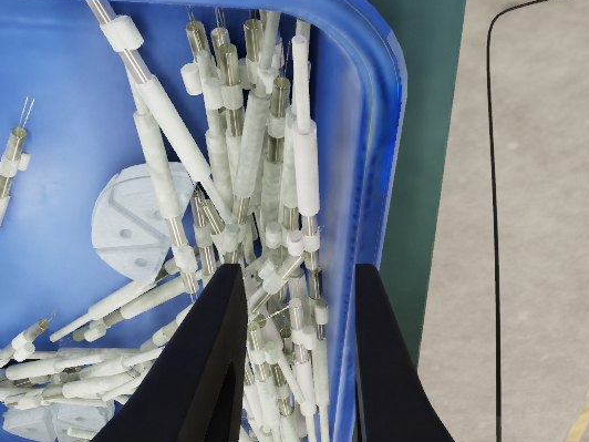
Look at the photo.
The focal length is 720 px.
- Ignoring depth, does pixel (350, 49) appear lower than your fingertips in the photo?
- No.
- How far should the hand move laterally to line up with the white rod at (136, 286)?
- About 5 cm left.
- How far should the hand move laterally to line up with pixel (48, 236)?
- About 7 cm left.
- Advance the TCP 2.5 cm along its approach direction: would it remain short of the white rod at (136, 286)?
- yes
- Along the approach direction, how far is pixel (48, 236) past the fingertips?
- It's 5 cm.
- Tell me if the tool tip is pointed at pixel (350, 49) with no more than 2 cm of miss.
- no
